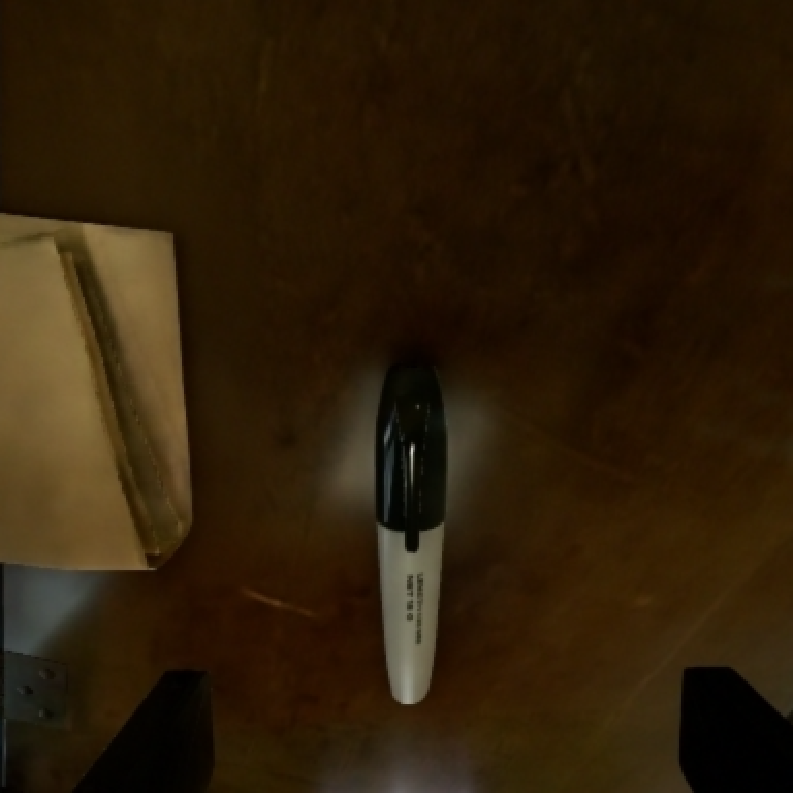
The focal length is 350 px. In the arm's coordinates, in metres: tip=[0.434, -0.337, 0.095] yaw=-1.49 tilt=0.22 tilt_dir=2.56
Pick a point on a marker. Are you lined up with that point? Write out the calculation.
Marker: pixel (416, 645)
Going straight down, the gripper lands at: (444, 520)
Gap right in the picture ~ -0.008 m
Gap up in the picture ~ -0.041 m
Picture right, in the arm's axes = (cos(yaw), sin(yaw)) = (cos(-1.49), sin(-1.49)) = (0.081, -0.997)
Picture up, in the arm's axes = (-sin(yaw), cos(yaw)) = (0.997, 0.081)
Move = gap right * picture right + gap up * picture up = -0.008 * (0.081, -0.997) + (-0.041) * (0.997, 0.081) = (-0.042, 0.005) m
Goal = tip + move = (0.434, -0.337) + (-0.042, 0.005) = (0.392, -0.332) m
Distance to move = sqrt((-0.042)**2 + 0.005**2) = 0.042 m
Lined up (within 0.02 m)? 0.042 >= 0.02, so no
